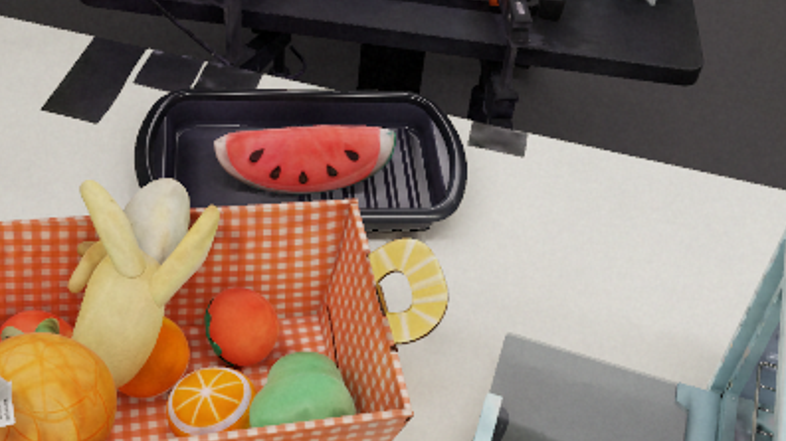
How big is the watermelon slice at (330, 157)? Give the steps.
True size ≈ 12.9 cm
Edge pixels: (221, 165), (391, 154)
Size in pixels = √((391 - 221)² + (165 - 154)²) = 170 px
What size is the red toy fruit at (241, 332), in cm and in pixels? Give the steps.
True size ≈ 5.2 cm
Edge pixels: (241, 286), (241, 365)
Size in pixels = 365 - 286 = 79 px
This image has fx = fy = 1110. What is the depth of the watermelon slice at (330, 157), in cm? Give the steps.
Depth = focal length · true size / size in pixels = 1110 · 12.9 / 170 = 84.2 cm
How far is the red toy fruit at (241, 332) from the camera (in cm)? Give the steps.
Depth = focal length · true size / size in pixels = 1110 · 5.2 / 79 = 73.1 cm
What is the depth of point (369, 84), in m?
1.304
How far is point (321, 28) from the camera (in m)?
1.017
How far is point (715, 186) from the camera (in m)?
0.954
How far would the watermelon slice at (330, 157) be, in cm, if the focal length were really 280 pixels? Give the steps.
Depth = focal length · true size / size in pixels = 280 · 12.9 / 170 = 21.2 cm
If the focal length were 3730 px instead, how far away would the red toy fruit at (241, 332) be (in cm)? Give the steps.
Depth = focal length · true size / size in pixels = 3730 · 5.2 / 79 = 245.5 cm
